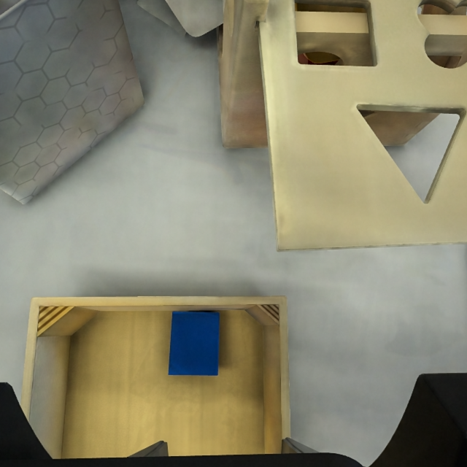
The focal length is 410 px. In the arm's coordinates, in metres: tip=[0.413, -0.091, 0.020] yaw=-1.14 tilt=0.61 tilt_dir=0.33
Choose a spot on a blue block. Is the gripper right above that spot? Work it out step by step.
Blue block: pixel (199, 327)
Going straight down, the gripper lands at: (212, 395)
Error right in the picture ~ -0.009 m
Error up in the picture ~ 0.043 m
Picture right, in the arm's axes = (cos(yaw), sin(yaw)) = (cos(-1.14), sin(-1.14)) = (0.418, -0.909)
Picture up, in the arm's axes = (-sin(yaw), cos(yaw)) = (0.909, 0.418)
Move = error right * picture right + error up * picture up = -0.009 * (0.418, -0.909) + 0.043 * (0.909, 0.418) = (0.035, 0.026) m
New position = tip + move = (0.413, -0.091) + (0.035, 0.026) = (0.448, -0.065) m
Length of the move = sqrt(0.035**2 + 0.026**2) = 0.044 m
Lined up (within 0.02 m)? 0.044 >= 0.02, so no
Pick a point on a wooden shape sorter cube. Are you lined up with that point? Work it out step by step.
Wooden shape sorter cube: pixel (322, 136)
Going straight down, the gripper lands at: (212, 395)
Error right in the picture ~ 0.039 m
Error up in the picture ~ 0.119 m
Picture right, in the arm's axes = (cos(yaw), sin(yaw)) = (cos(-1.14), sin(-1.14)) = (0.418, -0.909)
Picture up, in the arm's axes = (-sin(yaw), cos(yaw)) = (0.909, 0.418)
Move = error right * picture right + error up * picture up = 0.039 * (0.418, -0.909) + 0.119 * (0.909, 0.418) = (0.124, 0.014) m
New position = tip + move = (0.413, -0.091) + (0.124, 0.014) = (0.537, -0.077) m
Length of the move = sqrt(0.124**2 + 0.014**2) = 0.125 m
Lined up (within 0.02 m)? 0.125 >= 0.02, so no
